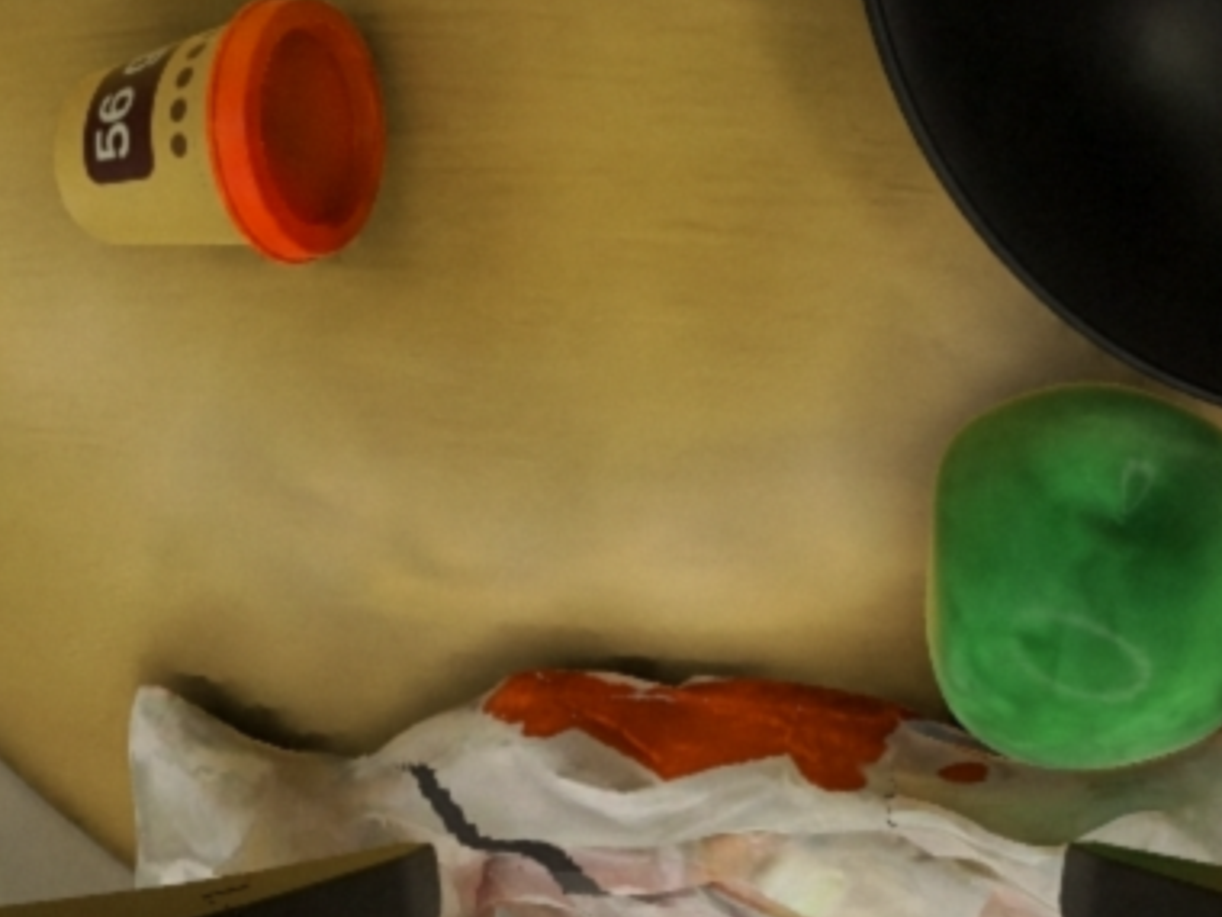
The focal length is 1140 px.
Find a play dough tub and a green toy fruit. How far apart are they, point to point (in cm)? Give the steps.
Play dough tub: pixel (139, 159), depth ≈ 18.0 cm
Green toy fruit: pixel (1098, 622), depth ≈ 19.2 cm
Difference across the image ≈ 19.2 cm
Depth difference = 19.2 - 18.0 = 1.2 cm
Straight-line distance = sqrt(difference across the image^2 + depth difference^2) = sqrt(19.2^2 + 1.2^2) = 19.2 cm
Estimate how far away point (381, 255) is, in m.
0.237
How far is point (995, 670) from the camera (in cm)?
20.4
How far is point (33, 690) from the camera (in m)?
0.334
